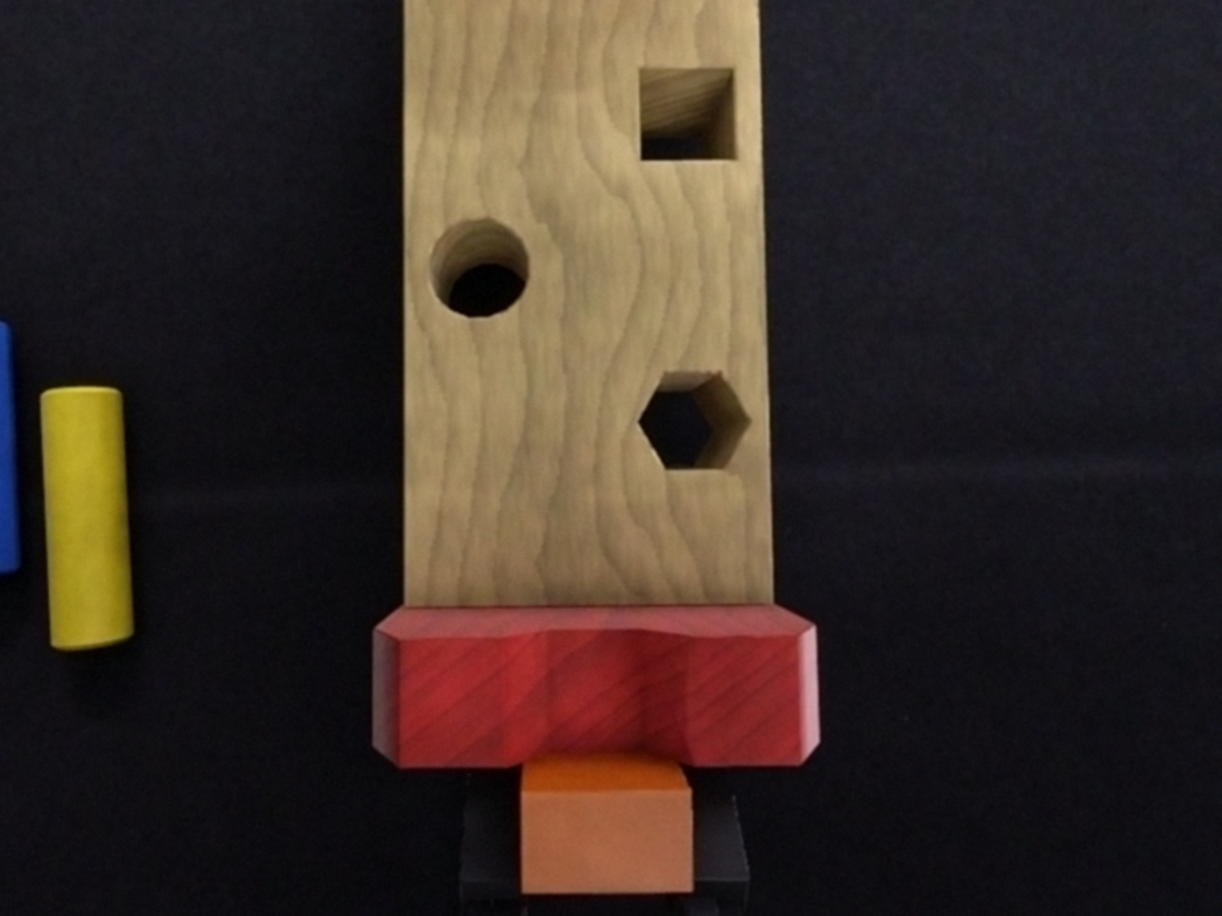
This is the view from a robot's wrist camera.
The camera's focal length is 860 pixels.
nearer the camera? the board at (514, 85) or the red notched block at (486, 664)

The red notched block is closer.

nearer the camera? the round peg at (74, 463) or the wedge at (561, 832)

The wedge is closer.

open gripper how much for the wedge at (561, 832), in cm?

Roughly 2.0 cm.

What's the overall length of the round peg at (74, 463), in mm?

It measures roughly 54 mm.

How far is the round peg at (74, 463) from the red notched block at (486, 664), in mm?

About 116 mm, straight-line.

